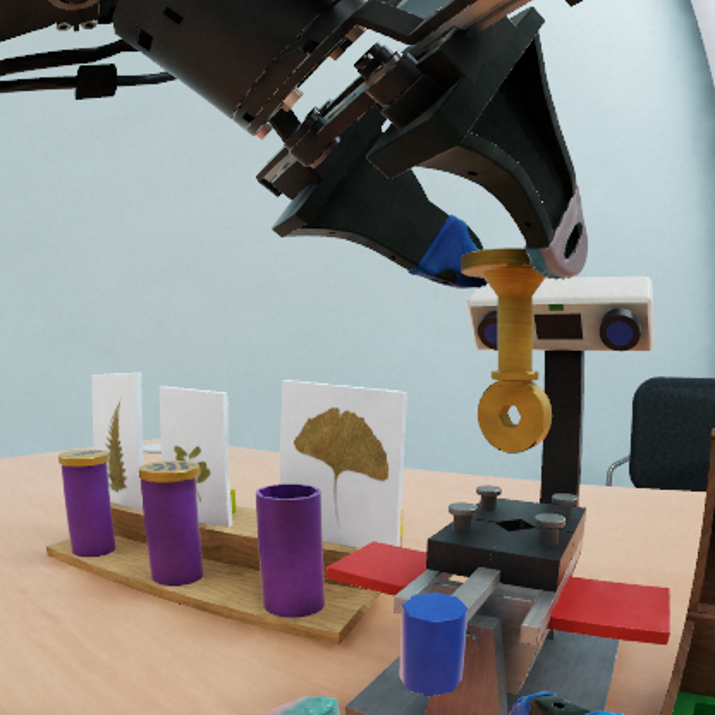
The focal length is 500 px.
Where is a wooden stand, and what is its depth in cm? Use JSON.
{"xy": [251, 581], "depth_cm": 29.9}
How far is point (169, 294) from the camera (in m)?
1.054
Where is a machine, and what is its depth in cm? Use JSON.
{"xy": [459, 695], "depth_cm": 15.2}
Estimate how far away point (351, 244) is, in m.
1.135
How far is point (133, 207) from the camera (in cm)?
102.0
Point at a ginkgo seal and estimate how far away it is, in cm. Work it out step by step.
Location: (492, 413)
Edge pixels: (501, 247), (524, 450)
Apparent size = sqrt((524 - 501)^2 + (450 - 247)^2) = 204 px
Physical size: about 7.3 cm
Depth = focal length * physical size / apparent size = 500 * 7.3 / 204 = 17.9 cm
